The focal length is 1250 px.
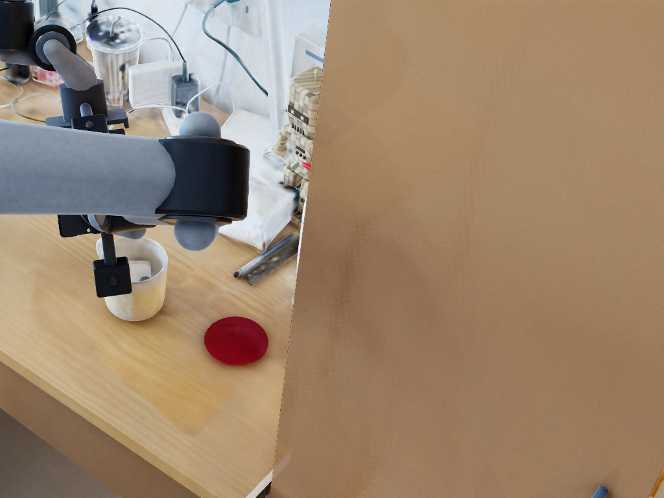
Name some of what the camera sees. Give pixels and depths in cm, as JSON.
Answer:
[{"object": "red round coaster", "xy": [231, 349], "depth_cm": 164.5}, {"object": "dark flat slab", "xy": [277, 256], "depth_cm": 177.0}]

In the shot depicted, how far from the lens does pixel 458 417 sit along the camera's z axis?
1.222 m

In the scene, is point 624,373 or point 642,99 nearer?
point 642,99

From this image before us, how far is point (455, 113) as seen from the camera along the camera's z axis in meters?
1.009

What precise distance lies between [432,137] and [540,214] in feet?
0.363

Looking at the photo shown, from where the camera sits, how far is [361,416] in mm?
1321

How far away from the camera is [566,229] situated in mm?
1006

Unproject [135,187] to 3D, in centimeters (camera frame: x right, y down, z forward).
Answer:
(-16.0, -5.0, 101.6)

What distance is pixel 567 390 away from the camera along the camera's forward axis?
1.107 meters

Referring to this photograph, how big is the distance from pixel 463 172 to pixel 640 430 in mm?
274

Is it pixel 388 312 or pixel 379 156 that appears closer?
pixel 379 156

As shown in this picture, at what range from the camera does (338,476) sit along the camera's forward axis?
1.413 meters

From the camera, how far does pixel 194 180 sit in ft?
3.359

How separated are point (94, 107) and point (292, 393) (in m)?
0.471

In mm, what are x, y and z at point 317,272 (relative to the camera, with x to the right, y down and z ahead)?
(-14, 23, 1233)

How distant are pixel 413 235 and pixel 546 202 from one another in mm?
155

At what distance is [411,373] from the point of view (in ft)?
4.035

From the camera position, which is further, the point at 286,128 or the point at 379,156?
the point at 286,128
